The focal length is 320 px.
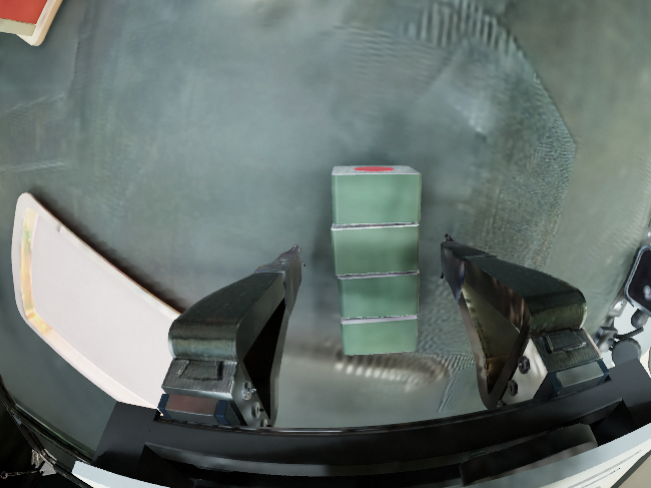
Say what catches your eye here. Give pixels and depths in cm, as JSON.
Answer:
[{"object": "green sushi slice", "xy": [398, 296], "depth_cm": 14.0}]

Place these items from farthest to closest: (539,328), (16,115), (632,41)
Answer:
(16,115) → (632,41) → (539,328)

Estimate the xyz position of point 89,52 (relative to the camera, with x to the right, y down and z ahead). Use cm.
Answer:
(-16.0, -12.6, 14.4)

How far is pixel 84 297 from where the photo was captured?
0.202 meters

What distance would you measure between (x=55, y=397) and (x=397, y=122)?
0.480 m

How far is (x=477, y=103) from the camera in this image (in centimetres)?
14.2

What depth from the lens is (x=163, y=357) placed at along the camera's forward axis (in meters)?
0.211

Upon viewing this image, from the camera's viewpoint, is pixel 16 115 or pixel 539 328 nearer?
pixel 539 328

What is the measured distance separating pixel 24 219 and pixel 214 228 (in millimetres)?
181

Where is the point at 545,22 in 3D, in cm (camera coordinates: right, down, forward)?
(12.4, -12.9, 11.9)

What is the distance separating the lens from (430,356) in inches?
7.63

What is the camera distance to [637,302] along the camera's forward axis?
0.147m

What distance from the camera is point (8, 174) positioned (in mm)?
177

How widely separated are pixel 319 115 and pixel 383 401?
0.195m

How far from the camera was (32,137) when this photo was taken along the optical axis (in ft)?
0.540

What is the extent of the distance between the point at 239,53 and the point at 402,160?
0.104 m

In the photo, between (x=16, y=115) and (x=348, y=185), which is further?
(x=16, y=115)

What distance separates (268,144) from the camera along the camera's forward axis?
158 mm
